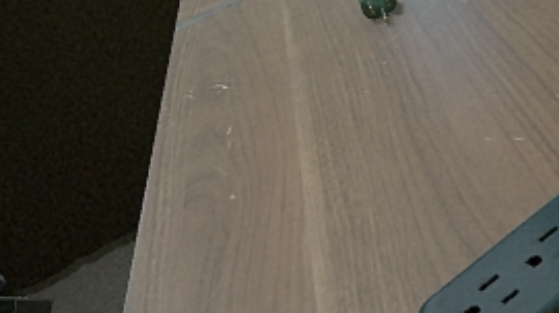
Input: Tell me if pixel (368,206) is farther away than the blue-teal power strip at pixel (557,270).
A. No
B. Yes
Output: B
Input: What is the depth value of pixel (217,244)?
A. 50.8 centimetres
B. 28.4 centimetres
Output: A
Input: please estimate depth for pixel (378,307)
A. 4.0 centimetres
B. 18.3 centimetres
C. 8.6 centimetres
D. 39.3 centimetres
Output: D
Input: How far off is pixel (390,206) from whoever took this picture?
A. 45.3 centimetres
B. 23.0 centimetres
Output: A
